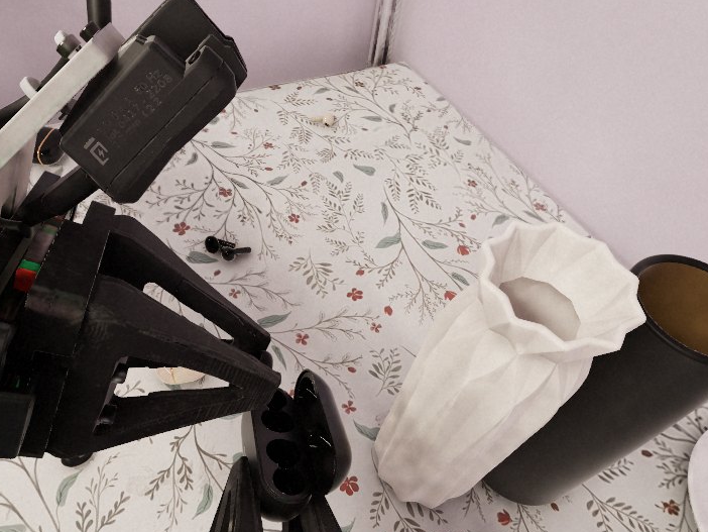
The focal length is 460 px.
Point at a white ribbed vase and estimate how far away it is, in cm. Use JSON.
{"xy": [450, 432], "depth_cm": 25.7}
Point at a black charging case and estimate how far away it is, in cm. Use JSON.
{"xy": [299, 426], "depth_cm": 21.3}
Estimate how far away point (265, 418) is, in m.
0.217
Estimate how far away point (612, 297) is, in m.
0.203
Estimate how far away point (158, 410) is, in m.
0.171
